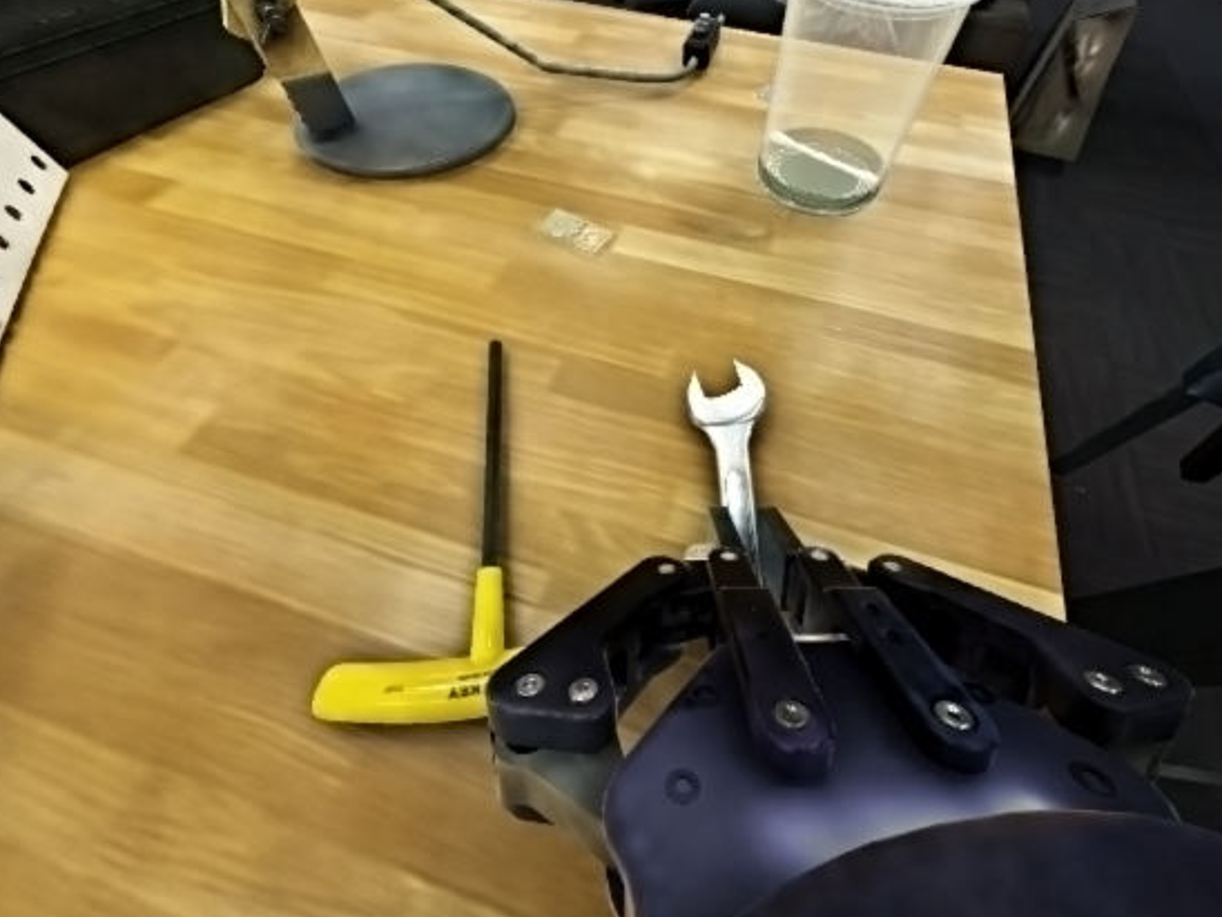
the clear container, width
approx. 8.0 cm
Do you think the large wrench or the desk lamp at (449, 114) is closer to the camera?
the large wrench
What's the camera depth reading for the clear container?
approx. 23.2 cm
